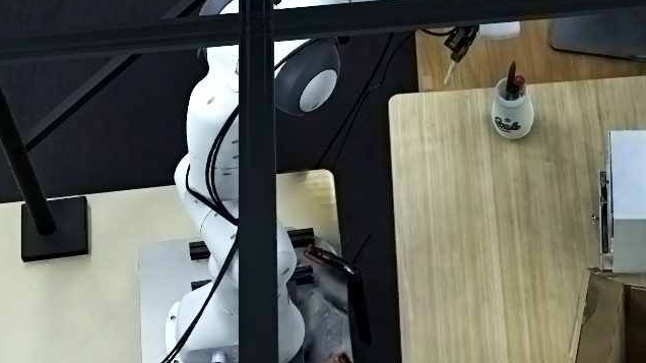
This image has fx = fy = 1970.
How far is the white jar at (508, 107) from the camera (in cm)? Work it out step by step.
True size ≈ 6.6 cm
Edge pixels: (492, 107), (533, 107)
Size in the image = 533 − 492 = 41 px
Distance from the camera = focal length × true size ÷ size in the image = 1970 × 6.6 ÷ 41 = 317.1 cm
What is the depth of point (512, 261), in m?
3.173
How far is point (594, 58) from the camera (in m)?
3.491
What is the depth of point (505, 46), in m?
3.543
